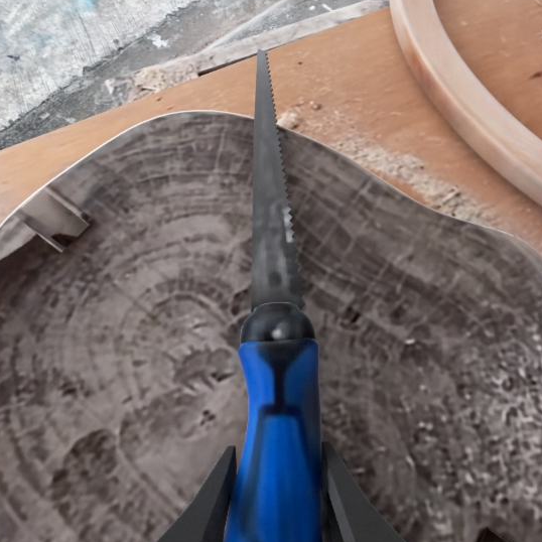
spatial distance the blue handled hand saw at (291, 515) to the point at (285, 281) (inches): 3.1
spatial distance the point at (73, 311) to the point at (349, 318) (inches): 5.2
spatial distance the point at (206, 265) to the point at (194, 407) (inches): 2.6
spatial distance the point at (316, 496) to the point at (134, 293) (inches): 4.5
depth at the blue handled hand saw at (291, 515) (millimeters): 98
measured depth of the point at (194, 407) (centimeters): 14.0
